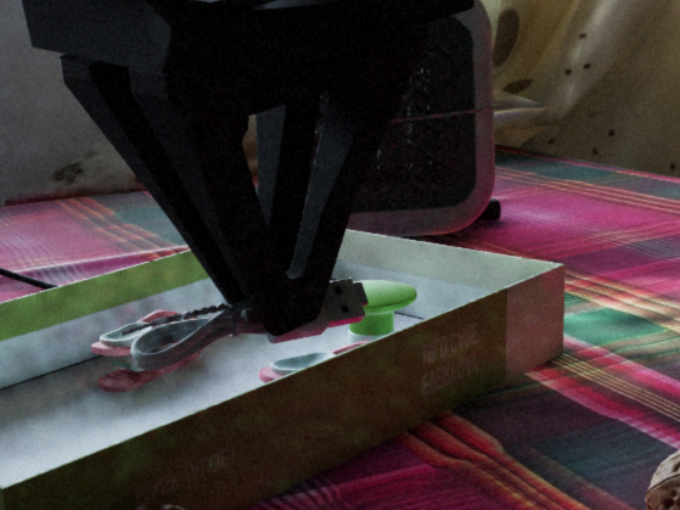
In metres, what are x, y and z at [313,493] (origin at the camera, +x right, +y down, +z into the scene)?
(-0.008, 0.073, 0.329)

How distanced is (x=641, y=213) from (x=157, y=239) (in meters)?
0.293

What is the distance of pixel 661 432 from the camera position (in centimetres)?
36.5

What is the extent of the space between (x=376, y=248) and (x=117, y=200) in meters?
0.357

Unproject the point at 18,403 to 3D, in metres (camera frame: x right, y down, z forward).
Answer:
(-0.123, 0.057, 0.403)

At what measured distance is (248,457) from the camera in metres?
0.316

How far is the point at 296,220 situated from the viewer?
279 millimetres

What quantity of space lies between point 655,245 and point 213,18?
1.422 feet

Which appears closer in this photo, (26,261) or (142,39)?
(142,39)

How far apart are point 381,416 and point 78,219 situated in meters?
0.433

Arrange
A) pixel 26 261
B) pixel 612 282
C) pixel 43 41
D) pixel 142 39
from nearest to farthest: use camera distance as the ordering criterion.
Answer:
pixel 142 39
pixel 43 41
pixel 612 282
pixel 26 261

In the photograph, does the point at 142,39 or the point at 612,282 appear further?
the point at 612,282

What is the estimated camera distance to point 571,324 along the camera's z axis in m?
0.476

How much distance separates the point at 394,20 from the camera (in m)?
0.228

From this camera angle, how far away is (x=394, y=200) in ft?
2.000

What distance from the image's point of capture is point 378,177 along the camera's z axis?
0.611 m

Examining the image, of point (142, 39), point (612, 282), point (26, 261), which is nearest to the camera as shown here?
point (142, 39)

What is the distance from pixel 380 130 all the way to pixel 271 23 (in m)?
0.046

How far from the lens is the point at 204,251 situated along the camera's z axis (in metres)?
0.263

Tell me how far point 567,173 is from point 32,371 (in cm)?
48.4

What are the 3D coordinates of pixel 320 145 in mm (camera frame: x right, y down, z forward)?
(-5, -26, 261)

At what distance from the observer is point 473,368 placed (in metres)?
0.394
